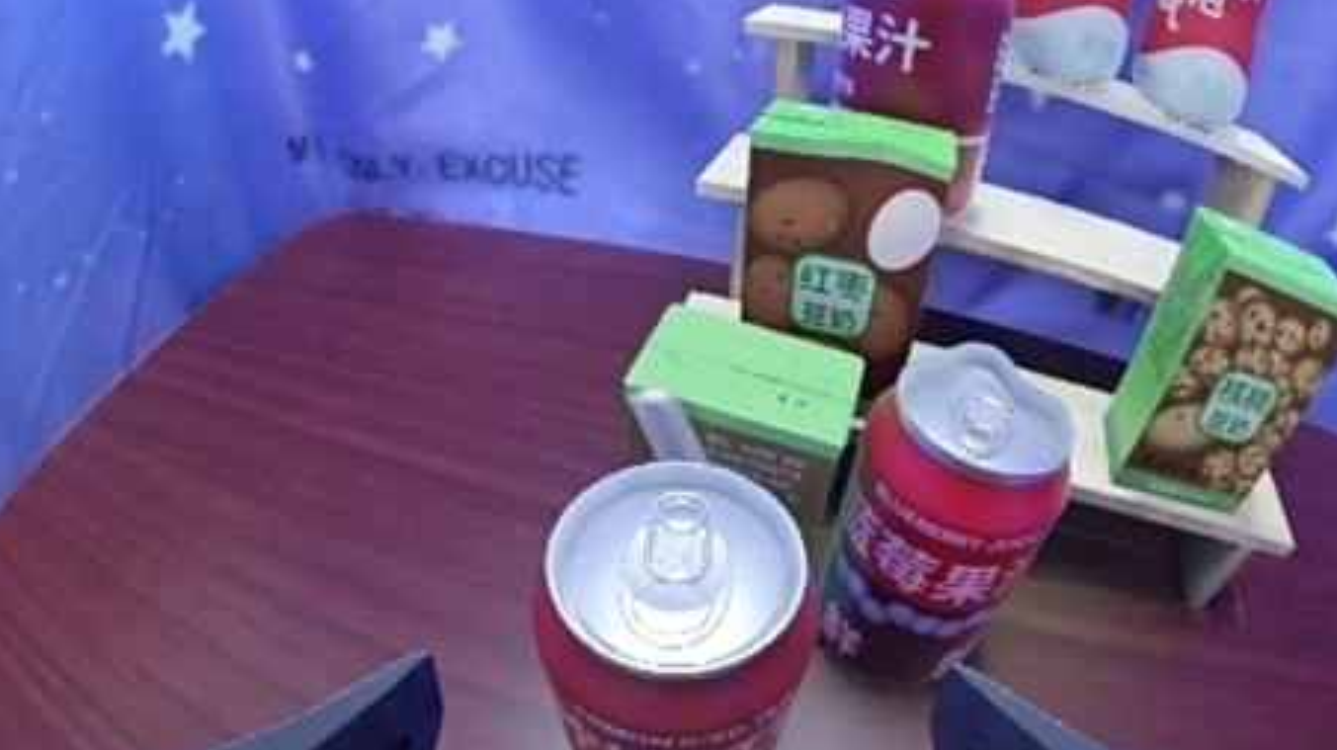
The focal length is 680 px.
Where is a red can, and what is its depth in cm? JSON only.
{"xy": [626, 626], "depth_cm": 13.2}
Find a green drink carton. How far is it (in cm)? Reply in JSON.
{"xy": [1208, 437], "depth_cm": 20.3}
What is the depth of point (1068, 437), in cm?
17.1
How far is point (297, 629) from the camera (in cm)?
24.4
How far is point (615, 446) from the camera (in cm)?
32.5
